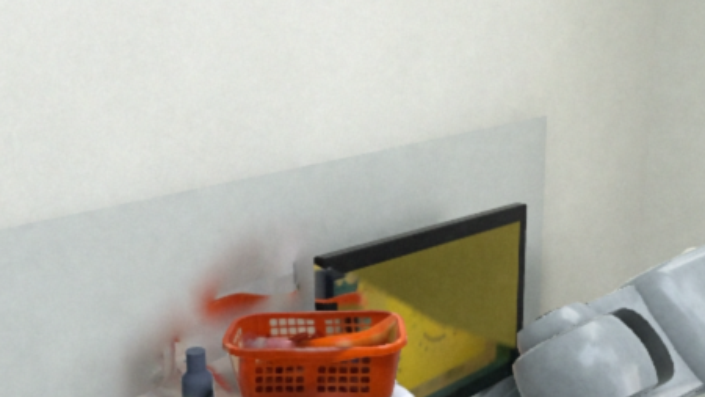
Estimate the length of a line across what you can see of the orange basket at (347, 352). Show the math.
Physical size ~ 16.2 cm
Opposite edges: (232, 362), (399, 358)
Size in the image = sqrt((399 - 232)**2 + (362 - 358)**2) = 167 px
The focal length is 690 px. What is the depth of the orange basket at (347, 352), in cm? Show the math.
Distance from the camera = focal length * physical size / size in the image = 690 * 16.2 / 167 = 66.9 cm
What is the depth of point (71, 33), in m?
0.667
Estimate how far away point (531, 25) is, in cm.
149.2
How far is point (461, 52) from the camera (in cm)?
126.5
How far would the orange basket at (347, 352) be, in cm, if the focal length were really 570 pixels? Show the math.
Distance from the camera = focal length * physical size / size in the image = 570 * 16.2 / 167 = 55.3 cm
